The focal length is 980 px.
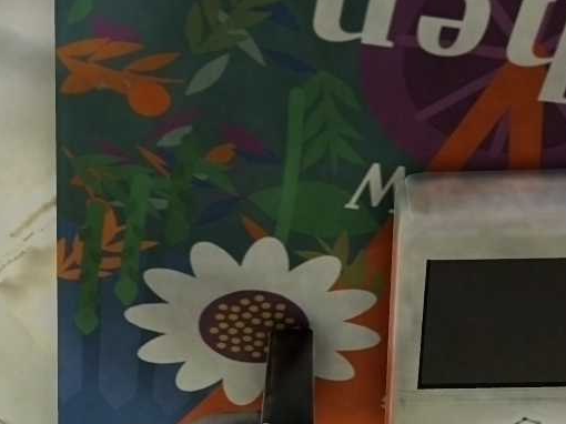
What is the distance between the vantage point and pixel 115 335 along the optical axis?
159 millimetres

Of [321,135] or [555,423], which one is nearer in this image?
[321,135]

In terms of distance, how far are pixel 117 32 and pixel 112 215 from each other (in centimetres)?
3.1

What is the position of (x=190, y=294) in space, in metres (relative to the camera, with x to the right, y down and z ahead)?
(-0.014, 0.013, 0.152)

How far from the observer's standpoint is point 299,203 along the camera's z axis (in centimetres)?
13.9

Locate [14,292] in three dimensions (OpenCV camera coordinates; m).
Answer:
(-0.056, 0.017, 0.206)

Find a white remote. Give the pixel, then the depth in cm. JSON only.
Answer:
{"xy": [549, 369], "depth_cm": 14.6}

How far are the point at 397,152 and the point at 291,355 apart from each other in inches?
1.42

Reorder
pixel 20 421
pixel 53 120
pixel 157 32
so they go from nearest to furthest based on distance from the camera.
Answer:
pixel 157 32 < pixel 53 120 < pixel 20 421

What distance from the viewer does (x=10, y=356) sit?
0.719ft

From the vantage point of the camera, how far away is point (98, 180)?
0.449 feet

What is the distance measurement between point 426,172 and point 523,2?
28mm

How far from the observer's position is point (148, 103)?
0.128 m

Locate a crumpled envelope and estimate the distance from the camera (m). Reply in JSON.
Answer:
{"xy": [7, 374], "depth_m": 0.223}

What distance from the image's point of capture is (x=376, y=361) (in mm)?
162

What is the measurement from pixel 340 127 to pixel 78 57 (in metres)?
0.035

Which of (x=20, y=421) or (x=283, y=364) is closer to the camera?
(x=283, y=364)

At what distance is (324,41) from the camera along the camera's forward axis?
12.1 cm

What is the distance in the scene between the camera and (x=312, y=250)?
0.145 meters
